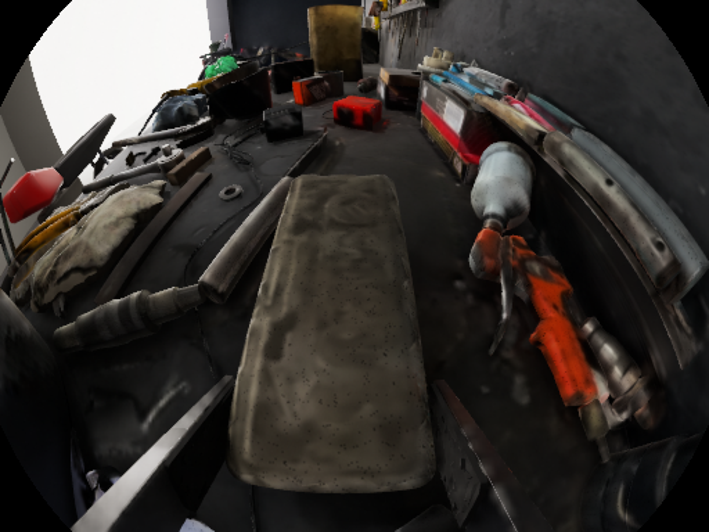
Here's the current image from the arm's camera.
Find the depth of the dirty off-white rag at pixel 93,245. Answer in inches. 6.7 in
How far do you reckon the ratchet at pixel 172,162 is from the flat brown bar at pixel 133,262 (inches)? 6.1 in
What's the distance to the ratchet at pixel 172,162 from the camera position (inches)? 10.4 in
From the camera, how far is point 393,380 (inches)? 3.4 in
From the viewpoint of this shot, is point 302,220 under 3 in away? Return a boolean. false
The orange spray gun at pixel 583,370 and the flat brown bar at pixel 133,262: which one is nearer to the camera? the orange spray gun
Who's farther from the camera here, point 417,78 or point 411,54? point 411,54
